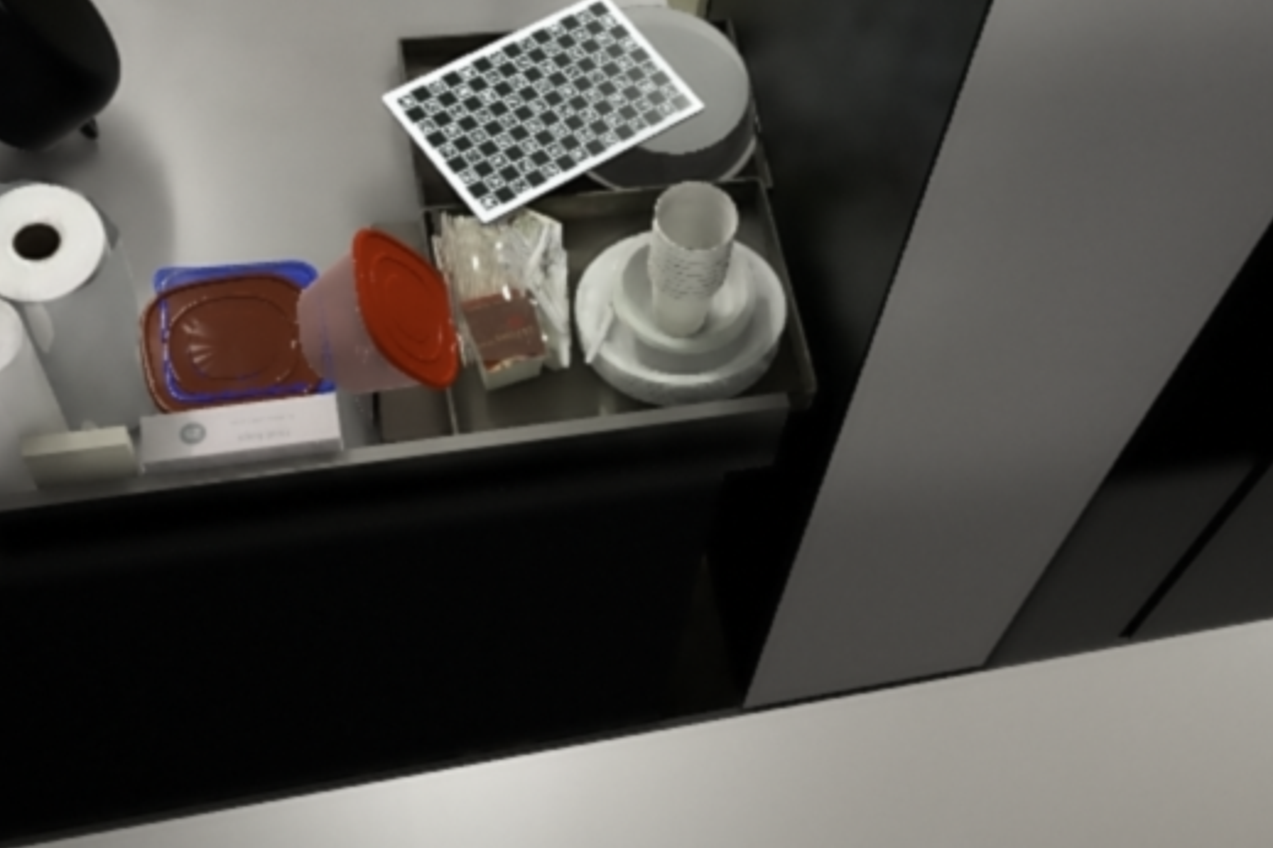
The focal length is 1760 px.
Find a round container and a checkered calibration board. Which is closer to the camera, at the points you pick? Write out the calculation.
Round container: at (322, 317), depth ≈ 175.9 cm
Checkered calibration board: at (508, 128), depth ≈ 196.6 cm
Comparison: 175.9 < 196.6
Closer: round container
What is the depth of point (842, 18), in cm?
174.3
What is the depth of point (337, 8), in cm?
213.0
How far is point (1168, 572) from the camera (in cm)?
267.0
